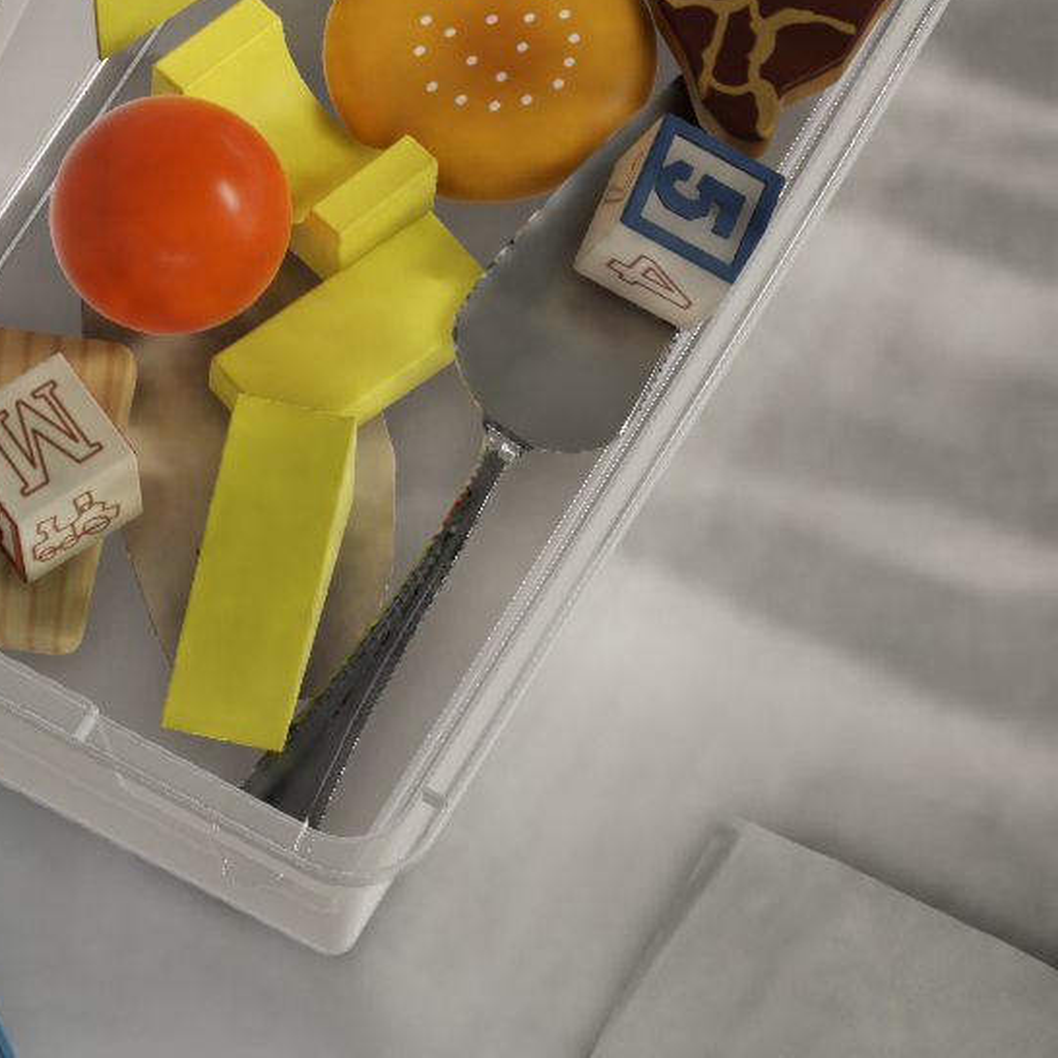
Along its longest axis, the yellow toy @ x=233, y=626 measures 0.07 m.
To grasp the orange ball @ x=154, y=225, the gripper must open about 0.05 m.
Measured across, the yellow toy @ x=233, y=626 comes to 0.03 m.
